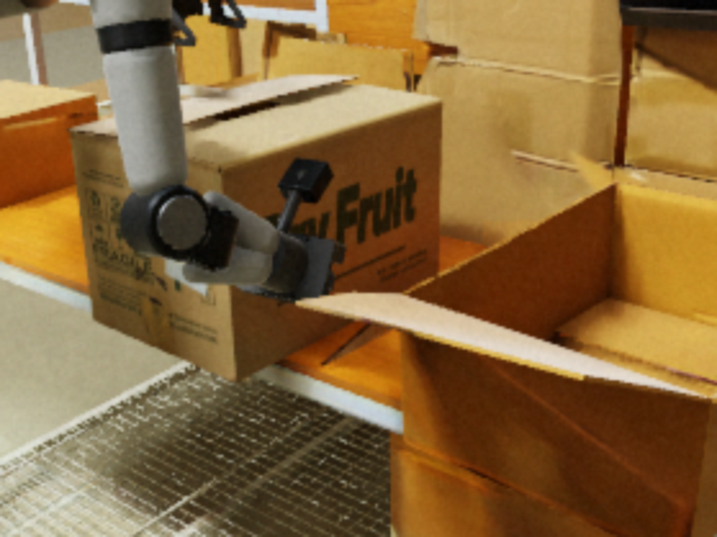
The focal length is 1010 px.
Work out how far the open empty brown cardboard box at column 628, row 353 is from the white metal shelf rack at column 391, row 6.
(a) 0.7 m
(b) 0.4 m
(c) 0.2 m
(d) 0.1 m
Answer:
a
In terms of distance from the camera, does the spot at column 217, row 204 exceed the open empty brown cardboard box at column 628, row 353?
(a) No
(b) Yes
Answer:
a
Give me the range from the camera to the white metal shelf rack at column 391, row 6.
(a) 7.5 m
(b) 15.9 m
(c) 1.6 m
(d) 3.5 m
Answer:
c
